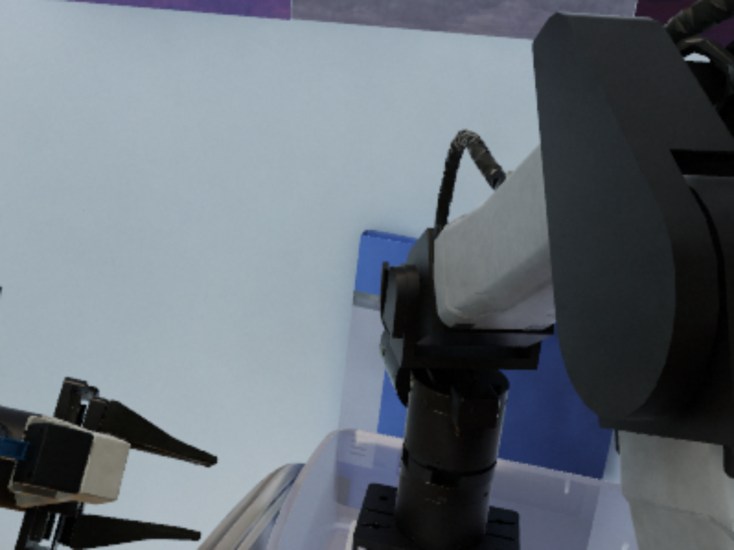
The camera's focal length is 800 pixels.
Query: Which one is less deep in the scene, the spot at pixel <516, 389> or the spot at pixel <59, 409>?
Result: spot at pixel <59, 409>
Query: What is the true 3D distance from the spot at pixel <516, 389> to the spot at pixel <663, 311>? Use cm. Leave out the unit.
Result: 53.0
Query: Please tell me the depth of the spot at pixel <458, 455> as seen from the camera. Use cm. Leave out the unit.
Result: 46.6
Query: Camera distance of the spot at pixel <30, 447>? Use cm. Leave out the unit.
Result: 37.8
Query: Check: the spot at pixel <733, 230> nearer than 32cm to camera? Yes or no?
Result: Yes.
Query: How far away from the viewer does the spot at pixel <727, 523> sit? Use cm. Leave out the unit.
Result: 18.4
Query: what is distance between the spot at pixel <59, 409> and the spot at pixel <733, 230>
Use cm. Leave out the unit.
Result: 38.0
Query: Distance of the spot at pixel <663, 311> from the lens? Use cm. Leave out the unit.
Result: 18.3
